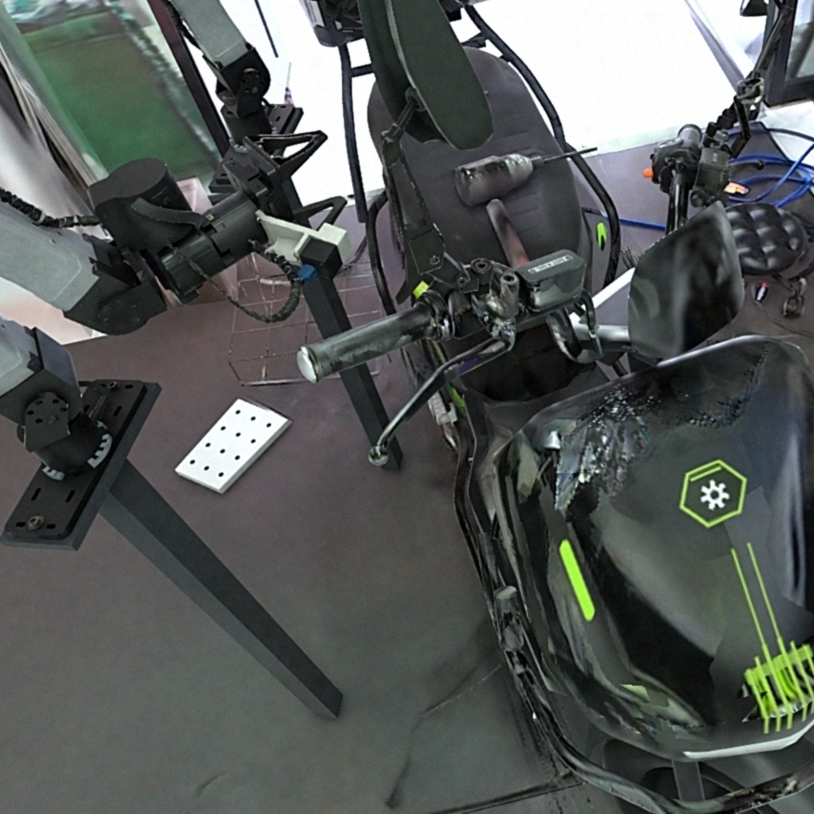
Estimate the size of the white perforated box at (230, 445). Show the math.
Real size ≈ 24.7 cm
Edge pixels: (195, 482), (265, 410)
Size in the image = √((265 − 195)² + (482 − 410)²) = 100 px
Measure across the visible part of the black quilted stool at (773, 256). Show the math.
Real size ≈ 32.0 cm
Edge pixels: (759, 202), (788, 314)
Size in the image = √((788 − 759)² + (314 − 202)²) = 116 px
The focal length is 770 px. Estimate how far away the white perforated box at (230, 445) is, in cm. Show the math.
Depth = focal length × real size ÷ size in the image = 770 × 24.7 ÷ 100 = 190.2 cm
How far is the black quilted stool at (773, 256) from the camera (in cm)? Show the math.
Depth = focal length × real size ÷ size in the image = 770 × 32.0 ÷ 116 = 212.4 cm
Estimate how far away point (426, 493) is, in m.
1.849
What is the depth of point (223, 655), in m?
1.645
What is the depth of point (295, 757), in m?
1.498
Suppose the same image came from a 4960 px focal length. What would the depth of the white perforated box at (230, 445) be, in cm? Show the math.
Depth = focal length × real size ÷ size in the image = 4960 × 24.7 ÷ 100 = 1225.1 cm
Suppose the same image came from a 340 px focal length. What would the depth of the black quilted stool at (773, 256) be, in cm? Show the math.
Depth = focal length × real size ÷ size in the image = 340 × 32.0 ÷ 116 = 93.8 cm
